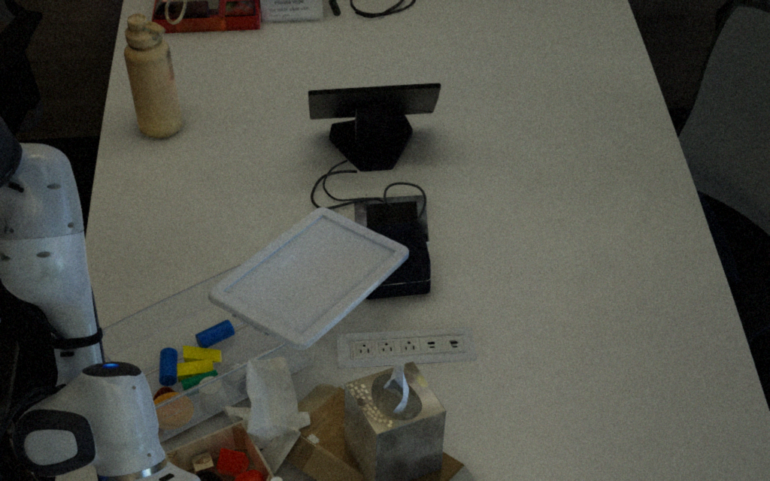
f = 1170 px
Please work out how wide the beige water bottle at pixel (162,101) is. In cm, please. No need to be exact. 9 cm
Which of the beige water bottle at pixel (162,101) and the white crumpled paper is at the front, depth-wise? the white crumpled paper
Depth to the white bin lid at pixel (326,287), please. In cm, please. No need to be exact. 196 cm
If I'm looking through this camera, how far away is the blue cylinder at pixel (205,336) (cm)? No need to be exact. 199 cm
